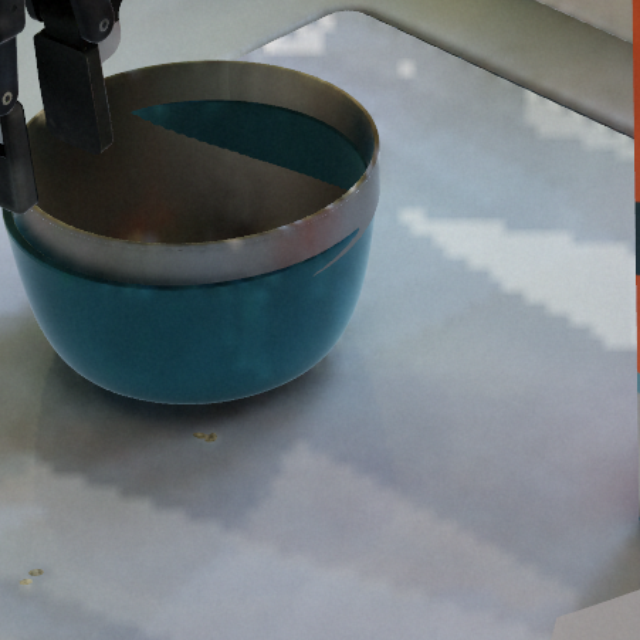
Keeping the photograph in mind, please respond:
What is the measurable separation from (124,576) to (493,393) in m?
0.142

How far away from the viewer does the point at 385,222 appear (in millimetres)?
1374

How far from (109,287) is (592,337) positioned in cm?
16.2

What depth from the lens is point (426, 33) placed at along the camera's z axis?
1493mm

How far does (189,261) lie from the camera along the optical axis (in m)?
1.239

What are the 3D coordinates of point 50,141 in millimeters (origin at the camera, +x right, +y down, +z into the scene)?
(-86, -57, 1315)

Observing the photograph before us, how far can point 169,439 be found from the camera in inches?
49.99

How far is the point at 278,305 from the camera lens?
1.254 m

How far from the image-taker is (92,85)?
3.995ft

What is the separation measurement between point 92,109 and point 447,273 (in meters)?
0.170

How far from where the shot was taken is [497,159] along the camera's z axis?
4.615 feet

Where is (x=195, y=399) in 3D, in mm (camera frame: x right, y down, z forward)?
(-38, 25, 1275)

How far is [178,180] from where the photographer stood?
1.345 m
